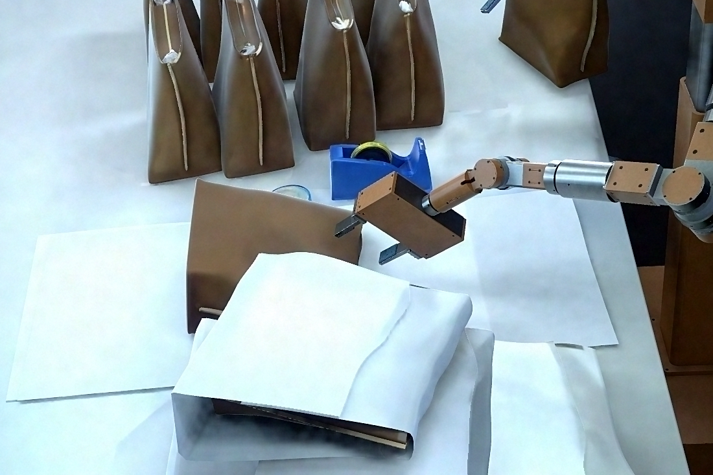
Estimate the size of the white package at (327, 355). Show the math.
Actual span ≈ 34.2 cm
Edge pixels: (192, 357), (452, 354)
Apparent span = √((452 - 192)² + (357 - 354)²) = 260 px
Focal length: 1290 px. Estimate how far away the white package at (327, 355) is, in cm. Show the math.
Depth = focal length × actual span / apparent span = 1290 × 34.2 / 260 = 169.7 cm
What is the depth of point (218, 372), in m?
1.612
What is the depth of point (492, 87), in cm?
276.3
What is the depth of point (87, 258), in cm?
238.5
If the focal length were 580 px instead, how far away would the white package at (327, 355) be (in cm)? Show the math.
Depth = focal length × actual span / apparent span = 580 × 34.2 / 260 = 76.3 cm
